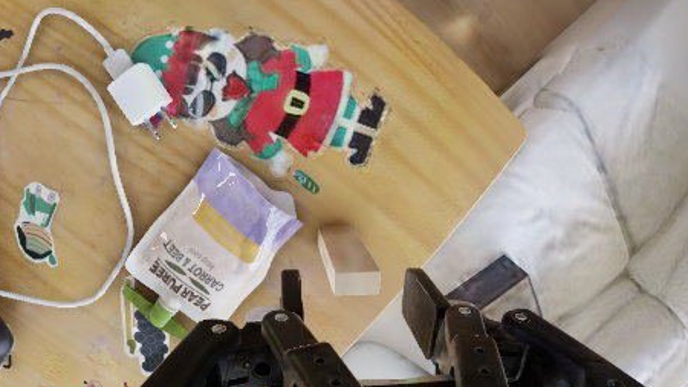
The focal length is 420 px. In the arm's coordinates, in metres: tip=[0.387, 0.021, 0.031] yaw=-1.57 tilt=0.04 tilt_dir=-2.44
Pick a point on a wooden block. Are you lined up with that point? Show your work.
Wooden block: pixel (340, 265)
Spot straight below the gripper: (317, 209)
Error right in the picture ~ 0.005 m
Error up in the picture ~ -0.012 m
Picture right, in the arm's axes = (cos(yaw), sin(yaw)) = (cos(-1.57), sin(-1.57)) = (0.001, -1.000)
Picture up, in the arm's axes = (-sin(yaw), cos(yaw)) = (1.000, 0.001)
Move = error right * picture right + error up * picture up = 0.005 * (0.001, -1.000) + (-0.012) * (1.000, 0.001) = (-0.012, -0.005) m
New position = tip + move = (0.387, 0.021) + (-0.012, -0.005) = (0.375, 0.016) m
Distance to move = sqrt((-0.012)**2 + (-0.005)**2) = 0.013 m
Lined up (within 0.02 m)? 0.013 < 0.02, so yes
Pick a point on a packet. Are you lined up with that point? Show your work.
Packet: pixel (207, 221)
Spot straight below the gripper: (317, 209)
Error right in the picture ~ -0.071 m
Error up in the picture ~ 0.000 m
Picture right, in the arm's axes = (cos(yaw), sin(yaw)) = (cos(-1.57), sin(-1.57)) = (0.001, -1.000)
Picture up, in the arm's axes = (-sin(yaw), cos(yaw)) = (1.000, 0.001)
Move = error right * picture right + error up * picture up = -0.071 * (0.001, -1.000) + 0.000 * (1.000, 0.001) = (0.000, 0.071) m
New position = tip + move = (0.387, 0.021) + (0.000, 0.071) = (0.387, 0.092) m
Distance to move = sqrt(0.000**2 + 0.071**2) = 0.071 m
Lined up (within 0.02 m)? 0.071 >= 0.02, so no
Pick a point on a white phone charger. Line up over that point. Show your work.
White phone charger: pixel (149, 94)
Spot straight below the gripper: (317, 209)
Error right in the picture ~ -0.101 m
Error up in the picture ~ 0.081 m
Picture right, in the arm's axes = (cos(yaw), sin(yaw)) = (cos(-1.57), sin(-1.57)) = (0.001, -1.000)
Picture up, in the arm's axes = (-sin(yaw), cos(yaw)) = (1.000, 0.001)
Move = error right * picture right + error up * picture up = -0.101 * (0.001, -1.000) + 0.081 * (1.000, 0.001) = (0.081, 0.101) m
New position = tip + move = (0.387, 0.021) + (0.081, 0.101) = (0.468, 0.122) m
Distance to move = sqrt(0.081**2 + 0.101**2) = 0.129 m
Lined up before the move (within 0.02 m)? 0.129 >= 0.02, so no
